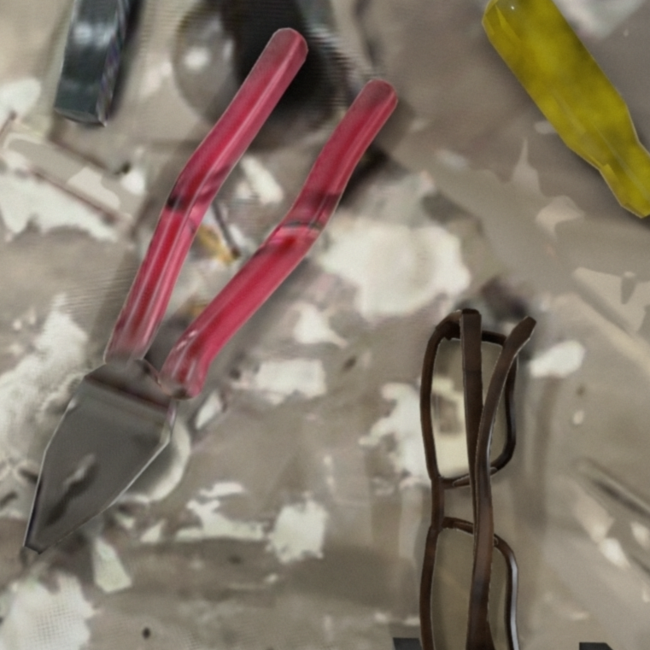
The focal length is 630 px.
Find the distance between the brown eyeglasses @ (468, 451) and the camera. 21.0 centimetres
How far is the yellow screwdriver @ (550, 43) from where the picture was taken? 22.1 centimetres
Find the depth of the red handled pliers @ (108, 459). 22.7 centimetres
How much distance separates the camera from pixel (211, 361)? 23.2 centimetres
